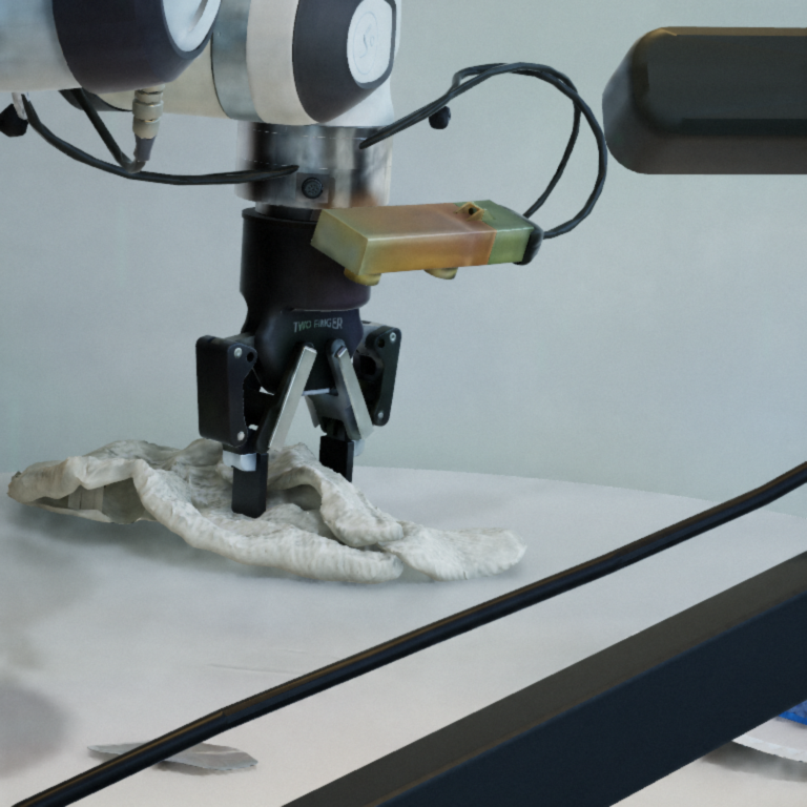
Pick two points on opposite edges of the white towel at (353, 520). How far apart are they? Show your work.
Actual size ≈ 26.3 cm
Endpoints: (65, 459), (523, 556)
Apparent size = √((523 - 65)² + (556 - 459)²) = 468 px
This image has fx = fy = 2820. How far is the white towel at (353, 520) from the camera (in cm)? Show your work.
Distance = focal length · actual size / apparent size = 2820 · 26.3 / 468 = 158.5 cm
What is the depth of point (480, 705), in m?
1.350
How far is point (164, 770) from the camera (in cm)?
123.6
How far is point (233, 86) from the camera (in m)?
1.464
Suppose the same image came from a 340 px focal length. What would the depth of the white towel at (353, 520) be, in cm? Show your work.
Distance = focal length · actual size / apparent size = 340 · 26.3 / 468 = 19.1 cm
